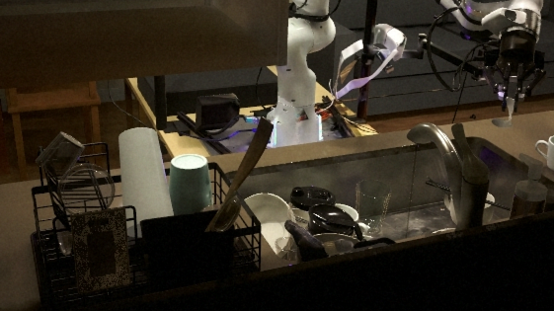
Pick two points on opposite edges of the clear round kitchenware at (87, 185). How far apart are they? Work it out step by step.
Physical size ≈ 8.4 cm
Opposite edges: (59, 183), (114, 187)
Apparent size = √((114 − 59)² + (187 − 183)²) = 55 px
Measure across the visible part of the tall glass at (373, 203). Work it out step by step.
Physical size ≈ 13.1 cm
Opposite edges: (373, 179), (373, 233)
Apparent size = 233 − 179 = 54 px
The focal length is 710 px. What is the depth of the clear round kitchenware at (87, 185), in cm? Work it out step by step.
Depth = focal length × physical size / apparent size = 710 × 8.4 / 55 = 108.4 cm
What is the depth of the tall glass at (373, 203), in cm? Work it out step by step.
Depth = focal length × physical size / apparent size = 710 × 13.1 / 54 = 172.2 cm
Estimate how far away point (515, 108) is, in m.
1.492
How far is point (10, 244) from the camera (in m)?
1.301
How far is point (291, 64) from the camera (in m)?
1.961
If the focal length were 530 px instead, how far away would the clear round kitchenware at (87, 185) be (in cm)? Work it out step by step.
Depth = focal length × physical size / apparent size = 530 × 8.4 / 55 = 80.9 cm
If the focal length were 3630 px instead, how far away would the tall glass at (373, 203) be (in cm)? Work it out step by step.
Depth = focal length × physical size / apparent size = 3630 × 13.1 / 54 = 880.6 cm
